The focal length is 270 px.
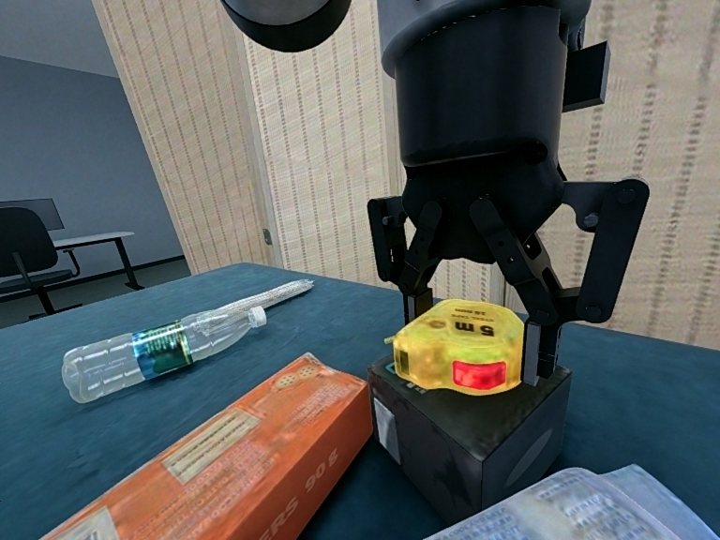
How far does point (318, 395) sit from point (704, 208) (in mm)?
605

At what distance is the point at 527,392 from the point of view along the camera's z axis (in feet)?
0.57

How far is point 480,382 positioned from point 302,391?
0.15 metres

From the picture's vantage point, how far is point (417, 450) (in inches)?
7.13

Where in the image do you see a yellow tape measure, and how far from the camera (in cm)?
(445, 346), 15.1 cm

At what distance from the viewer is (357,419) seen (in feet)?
0.72

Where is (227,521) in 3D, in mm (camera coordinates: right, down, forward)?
(-68, 130, 140)

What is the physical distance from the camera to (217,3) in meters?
0.80

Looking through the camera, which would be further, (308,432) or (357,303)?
(357,303)

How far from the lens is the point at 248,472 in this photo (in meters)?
0.17

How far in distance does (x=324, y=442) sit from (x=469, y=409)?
100 millimetres

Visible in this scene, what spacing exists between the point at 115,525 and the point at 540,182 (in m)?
0.27

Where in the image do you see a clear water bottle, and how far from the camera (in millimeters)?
(137, 365), 326 millimeters

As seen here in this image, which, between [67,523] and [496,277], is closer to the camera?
[67,523]

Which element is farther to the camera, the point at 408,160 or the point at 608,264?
the point at 408,160

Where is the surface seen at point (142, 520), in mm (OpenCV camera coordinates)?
(-116, 134, 145)

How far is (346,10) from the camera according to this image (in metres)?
0.20

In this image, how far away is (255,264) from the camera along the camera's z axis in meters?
0.92

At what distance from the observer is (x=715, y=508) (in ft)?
0.55
